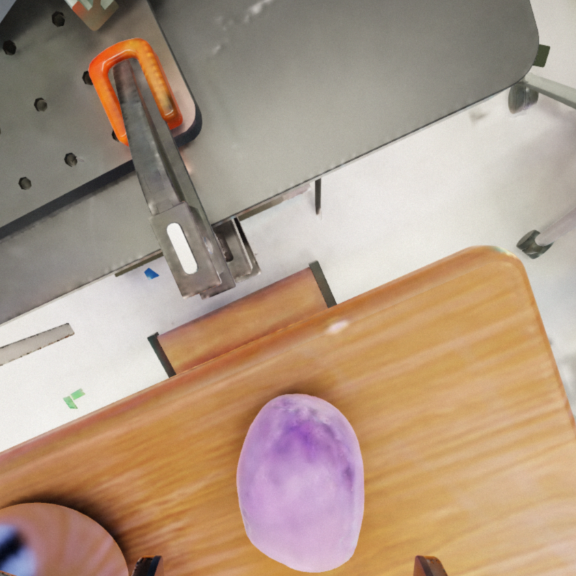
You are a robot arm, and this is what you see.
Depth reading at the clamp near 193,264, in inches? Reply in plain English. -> Close to 4.5 in.
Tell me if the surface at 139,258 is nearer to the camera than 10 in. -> Yep.
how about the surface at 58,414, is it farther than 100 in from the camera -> Nope.
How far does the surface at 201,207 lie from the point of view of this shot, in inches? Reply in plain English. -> Around 5.3 in.
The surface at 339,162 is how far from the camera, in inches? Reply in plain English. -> Estimated at 6.2 in.
